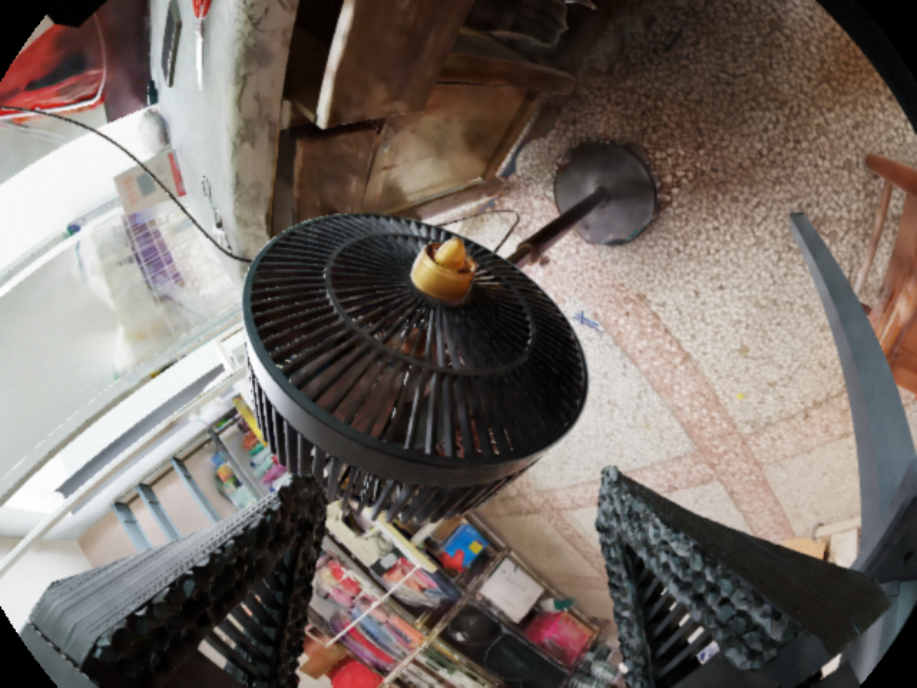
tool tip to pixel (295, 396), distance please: The fingertips are 10.1 centimeters from pixel (295, 396).
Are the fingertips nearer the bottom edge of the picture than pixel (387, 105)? Yes.
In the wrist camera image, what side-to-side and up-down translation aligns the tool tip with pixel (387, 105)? It needs 8.8 centimeters left and 20.5 centimeters up.
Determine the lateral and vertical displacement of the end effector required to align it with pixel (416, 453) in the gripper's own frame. You'd move 2.0 centimeters left and 3.4 centimeters down.
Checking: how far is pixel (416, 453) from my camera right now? Estimated at 16.2 centimeters.
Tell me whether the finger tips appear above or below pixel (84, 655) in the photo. In the photo, the finger tips are above pixel (84, 655).
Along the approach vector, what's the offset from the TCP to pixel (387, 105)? 37.8 centimeters forward.
